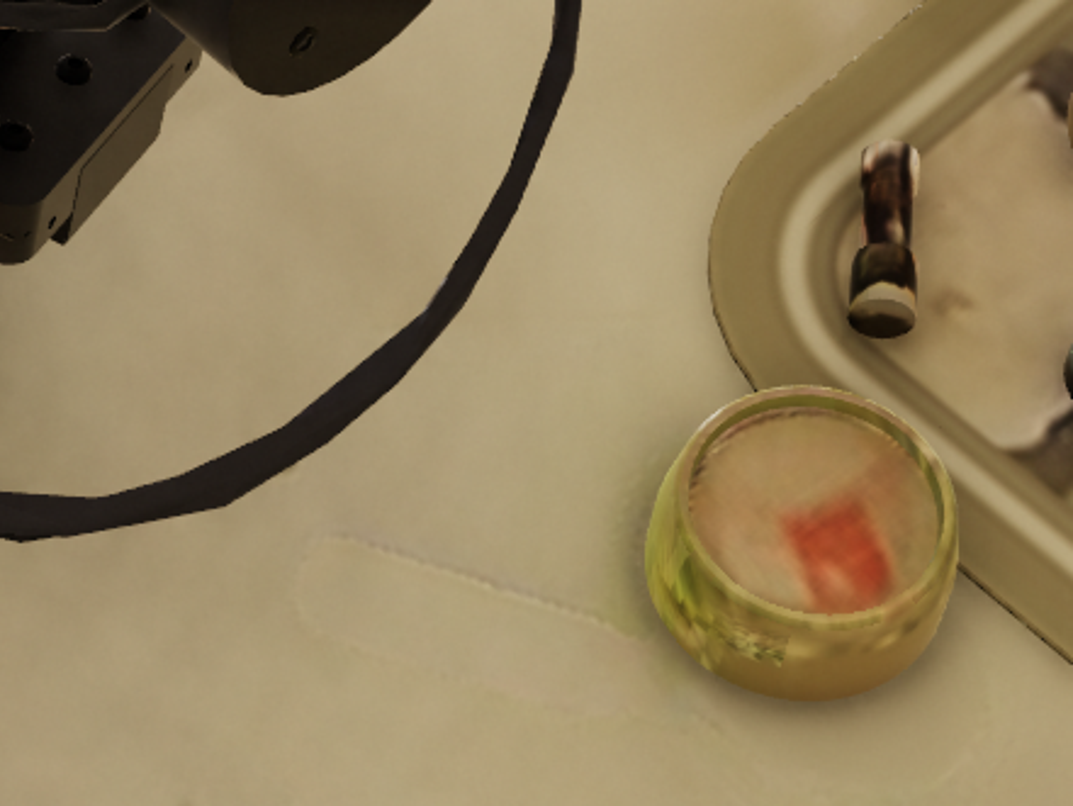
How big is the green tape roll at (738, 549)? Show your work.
Real size ≈ 5.4 cm
Edges: (746, 688), (863, 396)
Size in the image = √((863 - 746)² + (688 - 396)²) = 315 px
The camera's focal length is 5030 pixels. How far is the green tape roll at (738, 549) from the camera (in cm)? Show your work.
Distance from the camera = focal length × real size / size in the image = 5030 × 5.4 / 315 = 86.2 cm
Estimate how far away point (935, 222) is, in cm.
90.3
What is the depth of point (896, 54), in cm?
92.2
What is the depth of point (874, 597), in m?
0.842
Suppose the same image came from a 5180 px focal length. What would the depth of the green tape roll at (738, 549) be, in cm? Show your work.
Distance from the camera = focal length × real size / size in the image = 5180 × 5.4 / 315 = 88.8 cm
